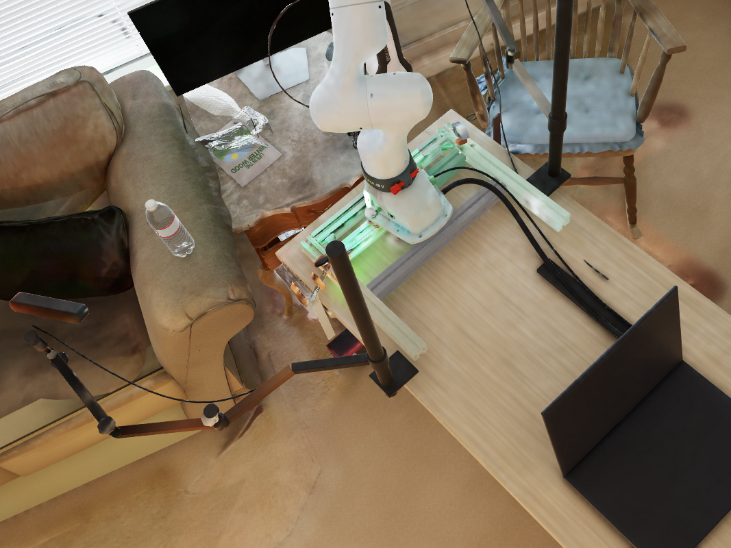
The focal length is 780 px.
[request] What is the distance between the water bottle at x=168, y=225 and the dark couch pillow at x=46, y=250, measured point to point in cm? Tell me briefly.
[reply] Around 40 centimetres.
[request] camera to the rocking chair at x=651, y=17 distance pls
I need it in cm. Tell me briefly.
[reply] Depth: 218 centimetres.
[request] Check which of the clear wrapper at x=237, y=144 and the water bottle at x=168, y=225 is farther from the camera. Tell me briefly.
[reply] The clear wrapper, it's more distant.
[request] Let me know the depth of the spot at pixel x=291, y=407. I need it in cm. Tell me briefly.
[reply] 252 centimetres or so.
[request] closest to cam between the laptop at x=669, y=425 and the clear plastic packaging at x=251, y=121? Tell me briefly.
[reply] The laptop sits closer.
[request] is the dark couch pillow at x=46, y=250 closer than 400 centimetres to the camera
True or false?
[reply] True
